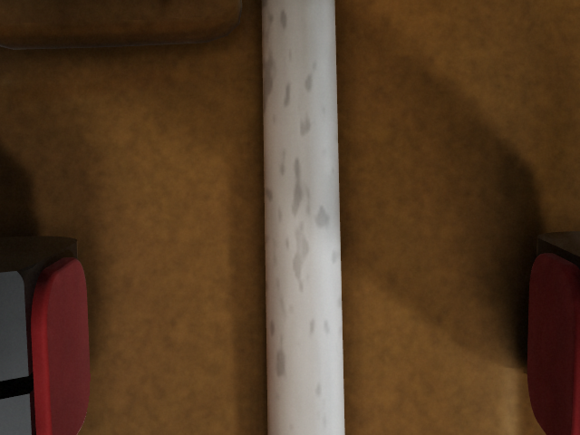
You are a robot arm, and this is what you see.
Quick sanity check: the white tube at pixel (291,43) more than 0.3 meters out from the camera? Answer yes or no.
Answer: No
Determine whether the spot at (134,286) is located at a distance greater than 0.27 meters from the camera. Answer yes or no.
Answer: No
Range to the spot at (478,336)? Use a full sentence.
Answer: The distance from the camera to the spot at (478,336) is 0.158 meters.
Does the spot at (512,128) lie beyond 0.37 meters of the camera? Answer yes or no.
Answer: No
Less than 0.3 meters from the camera: is that where the spot at (30,93) is? Answer yes or no.
Answer: Yes
What's the distance from my viewpoint to the spot at (132,12)? Use a full sentence.
Answer: Seen from the camera, the spot at (132,12) lies at a depth of 0.153 meters.
